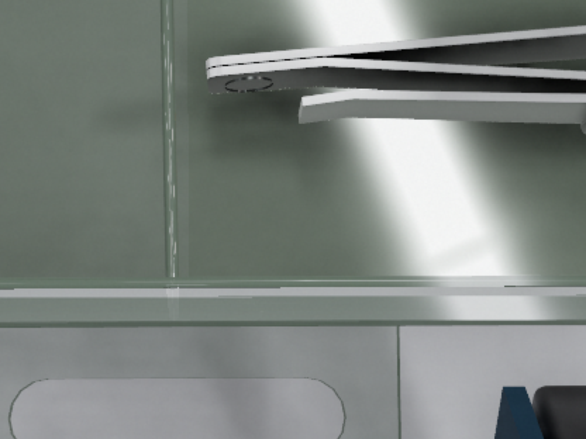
The depth at the surface at (195,429) is 15.0 centimeters.
The metal nail clipper @ (406,65) lies at roughly 14.5 centimeters from the camera.
Seen from the camera, the surface at (454,415) lies at a depth of 15.2 centimeters.
